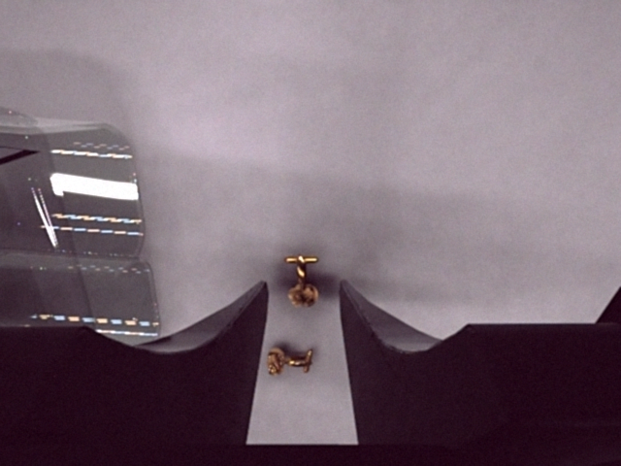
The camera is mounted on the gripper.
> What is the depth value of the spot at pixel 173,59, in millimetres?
Approximately 119 mm.
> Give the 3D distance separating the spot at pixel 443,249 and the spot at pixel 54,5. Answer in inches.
7.5 in
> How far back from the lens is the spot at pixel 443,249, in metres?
The camera is 0.150 m from the spot at pixel 443,249.
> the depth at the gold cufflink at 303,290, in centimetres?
It's roughly 15.1 cm from the lens.
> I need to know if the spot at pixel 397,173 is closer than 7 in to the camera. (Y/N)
Y
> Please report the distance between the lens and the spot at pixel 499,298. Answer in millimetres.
Estimated at 162 mm.
